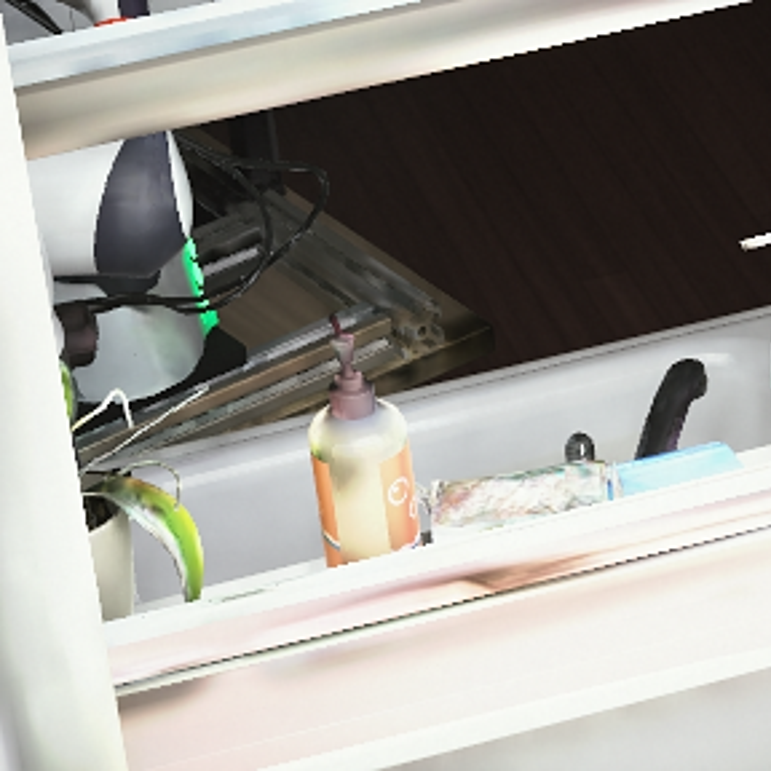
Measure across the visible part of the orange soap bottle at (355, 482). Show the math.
Real size ≈ 6.1 cm
Opposite edges: (316, 488), (411, 475)
Size in the image = √((411 - 316)² + (488 - 475)²) = 96 px
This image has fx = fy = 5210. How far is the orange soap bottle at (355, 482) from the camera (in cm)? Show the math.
Distance = focal length · real size / size in the image = 5210 · 6.1 / 96 = 331.1 cm
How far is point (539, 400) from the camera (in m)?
4.019
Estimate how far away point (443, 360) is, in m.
4.276
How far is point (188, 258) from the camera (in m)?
4.182
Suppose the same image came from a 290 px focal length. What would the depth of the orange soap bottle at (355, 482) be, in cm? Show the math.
Distance = focal length · real size / size in the image = 290 · 6.1 / 96 = 18.4 cm
